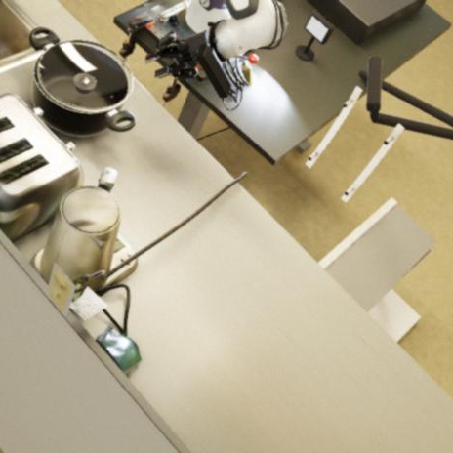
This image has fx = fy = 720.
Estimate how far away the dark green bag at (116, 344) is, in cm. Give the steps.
True size ~ 10.2 cm
Endpoints: (103, 331), (136, 365)
Size in pixels = sqrt((136 - 103)**2 + (365 - 331)**2) = 47 px
Depth = focal length * true size / size in pixels = 720 * 10.2 / 47 = 156.3 cm
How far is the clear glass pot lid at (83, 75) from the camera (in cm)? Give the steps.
True size ~ 24.9 cm
Endpoints: (37, 64), (132, 88)
Size in pixels = sqrt((132 - 37)**2 + (88 - 64)**2) = 98 px
Depth = focal length * true size / size in pixels = 720 * 24.9 / 98 = 182.9 cm
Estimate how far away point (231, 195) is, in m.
1.925
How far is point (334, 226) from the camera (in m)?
3.263
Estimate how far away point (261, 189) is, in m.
3.259
